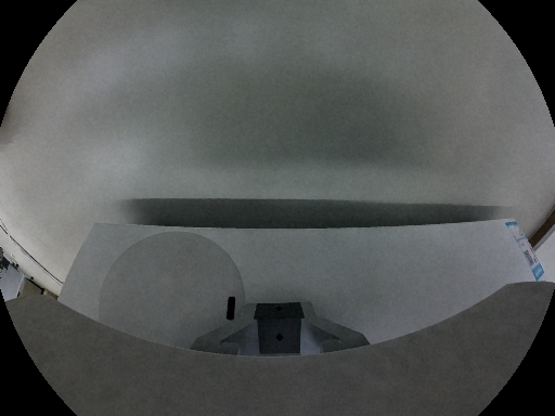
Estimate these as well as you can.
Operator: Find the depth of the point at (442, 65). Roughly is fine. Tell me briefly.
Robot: About 8 cm from the camera.
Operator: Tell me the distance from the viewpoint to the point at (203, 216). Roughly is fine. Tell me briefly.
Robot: Roughly 19 cm.
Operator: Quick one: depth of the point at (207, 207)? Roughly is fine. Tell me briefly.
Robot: Roughly 18 cm.
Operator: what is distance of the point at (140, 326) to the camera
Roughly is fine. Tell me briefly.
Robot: It's roughly 8 cm from the lens.
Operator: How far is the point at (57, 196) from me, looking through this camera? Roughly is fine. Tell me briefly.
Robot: Somewhere near 16 cm.
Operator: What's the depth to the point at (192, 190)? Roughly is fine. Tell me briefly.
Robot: Roughly 16 cm from the viewpoint.
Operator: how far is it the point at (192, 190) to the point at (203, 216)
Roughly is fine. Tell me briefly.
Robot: Somewhere around 3 cm.
